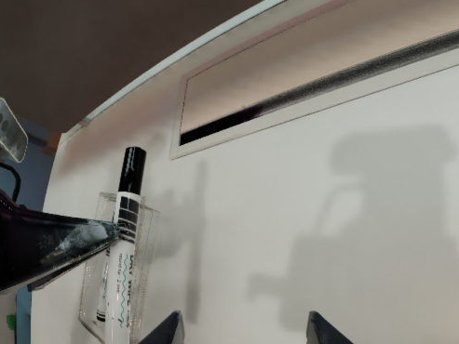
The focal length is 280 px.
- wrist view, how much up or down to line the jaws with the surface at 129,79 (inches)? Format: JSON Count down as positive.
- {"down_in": -4.2}
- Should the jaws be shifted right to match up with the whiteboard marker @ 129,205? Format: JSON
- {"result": false}
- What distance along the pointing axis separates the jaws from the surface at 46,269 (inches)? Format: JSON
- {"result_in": 1.7}
